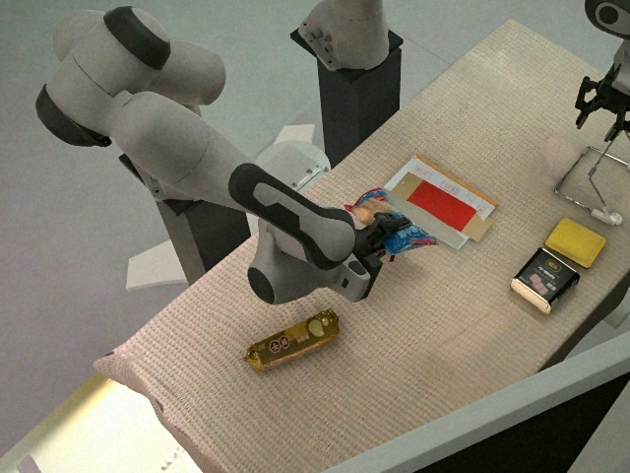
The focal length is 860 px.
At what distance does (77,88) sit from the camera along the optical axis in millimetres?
1171

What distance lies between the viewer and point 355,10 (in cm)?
180.2

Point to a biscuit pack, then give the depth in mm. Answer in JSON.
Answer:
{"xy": [278, 347], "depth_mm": 1553}

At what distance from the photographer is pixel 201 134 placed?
3.957 feet

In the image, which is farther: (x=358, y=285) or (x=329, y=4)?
(x=329, y=4)

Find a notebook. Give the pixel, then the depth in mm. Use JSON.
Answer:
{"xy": [431, 227], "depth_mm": 1715}

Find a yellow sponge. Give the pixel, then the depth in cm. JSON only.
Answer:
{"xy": [581, 238], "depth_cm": 165.4}

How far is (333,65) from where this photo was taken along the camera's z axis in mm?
1940

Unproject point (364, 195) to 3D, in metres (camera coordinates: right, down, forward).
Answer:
(0.097, -0.080, 1.670)

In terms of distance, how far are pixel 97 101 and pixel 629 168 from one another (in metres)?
1.111

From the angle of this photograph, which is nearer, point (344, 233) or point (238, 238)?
point (344, 233)

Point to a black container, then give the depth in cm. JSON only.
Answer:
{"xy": [543, 291], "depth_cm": 158.5}

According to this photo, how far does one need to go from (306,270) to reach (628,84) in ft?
2.033

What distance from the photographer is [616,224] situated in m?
1.680

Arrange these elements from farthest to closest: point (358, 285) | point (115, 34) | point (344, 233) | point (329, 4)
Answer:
1. point (329, 4)
2. point (358, 285)
3. point (344, 233)
4. point (115, 34)

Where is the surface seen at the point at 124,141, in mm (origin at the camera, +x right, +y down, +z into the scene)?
(-259, -129, 1166)

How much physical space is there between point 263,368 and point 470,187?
570 mm

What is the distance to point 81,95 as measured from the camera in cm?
117.3

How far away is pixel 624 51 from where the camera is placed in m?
1.451

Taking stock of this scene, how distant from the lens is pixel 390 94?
2.075 meters

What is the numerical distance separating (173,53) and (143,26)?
0.902ft
